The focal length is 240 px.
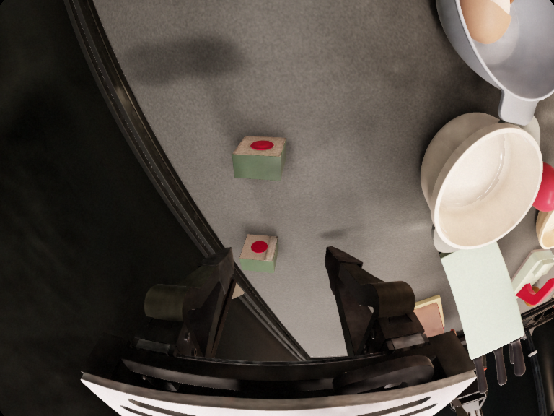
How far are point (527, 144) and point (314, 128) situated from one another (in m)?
0.185

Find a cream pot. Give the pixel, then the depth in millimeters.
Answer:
[502, 159], 154 millimeters

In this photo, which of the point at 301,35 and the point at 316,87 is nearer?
the point at 301,35

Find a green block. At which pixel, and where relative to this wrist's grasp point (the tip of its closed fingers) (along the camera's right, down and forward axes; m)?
(256, 159), offset (-0.017, -0.066, 0.006)

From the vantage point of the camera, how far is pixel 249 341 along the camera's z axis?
0.338 m

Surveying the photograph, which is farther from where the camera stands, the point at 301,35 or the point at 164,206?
the point at 164,206

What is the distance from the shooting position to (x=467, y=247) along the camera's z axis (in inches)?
6.44

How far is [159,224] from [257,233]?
10.9 centimetres

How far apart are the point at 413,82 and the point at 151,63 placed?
21.9 centimetres

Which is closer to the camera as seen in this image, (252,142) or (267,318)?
(252,142)

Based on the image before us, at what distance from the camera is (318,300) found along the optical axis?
1.129ft

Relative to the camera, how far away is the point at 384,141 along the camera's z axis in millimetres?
180

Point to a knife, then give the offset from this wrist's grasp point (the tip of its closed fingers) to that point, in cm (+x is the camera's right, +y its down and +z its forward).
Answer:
(482, 377), offset (23.9, 16.6, -1.3)

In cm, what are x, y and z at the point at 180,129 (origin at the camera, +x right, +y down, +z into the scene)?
(-9.0, -7.3, 20.0)

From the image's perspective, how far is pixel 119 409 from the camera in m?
0.057

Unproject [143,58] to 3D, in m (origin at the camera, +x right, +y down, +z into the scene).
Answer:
(-0.119, -0.133, 0.158)

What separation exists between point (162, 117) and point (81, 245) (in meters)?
0.134

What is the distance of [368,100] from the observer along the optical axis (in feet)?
0.528

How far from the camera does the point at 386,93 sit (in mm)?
155

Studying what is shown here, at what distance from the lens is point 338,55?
144 millimetres
